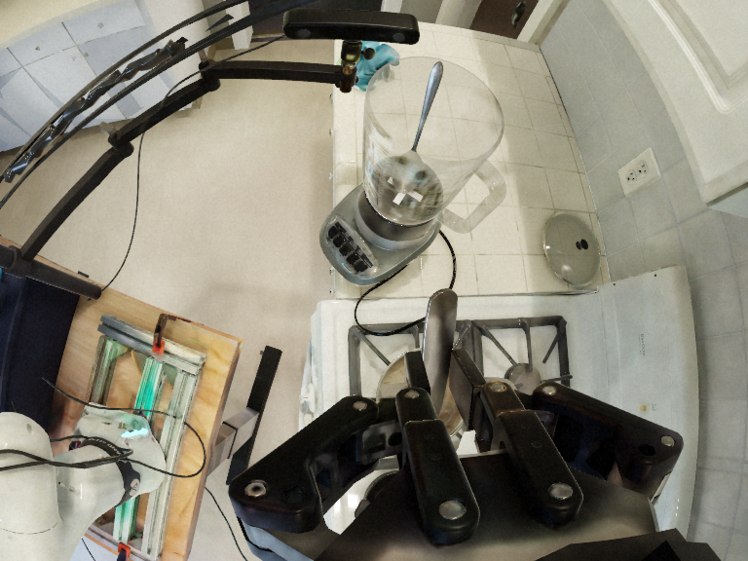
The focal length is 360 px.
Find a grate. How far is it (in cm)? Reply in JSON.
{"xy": [560, 323], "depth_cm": 67.7}
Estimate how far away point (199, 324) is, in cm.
72.1
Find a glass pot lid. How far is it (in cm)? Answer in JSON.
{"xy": [581, 260], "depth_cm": 68.1}
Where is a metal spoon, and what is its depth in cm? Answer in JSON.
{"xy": [434, 85], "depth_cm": 35.3}
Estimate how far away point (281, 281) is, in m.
1.539
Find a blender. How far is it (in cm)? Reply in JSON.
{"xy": [336, 236], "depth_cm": 57.0}
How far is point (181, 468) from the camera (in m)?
0.580
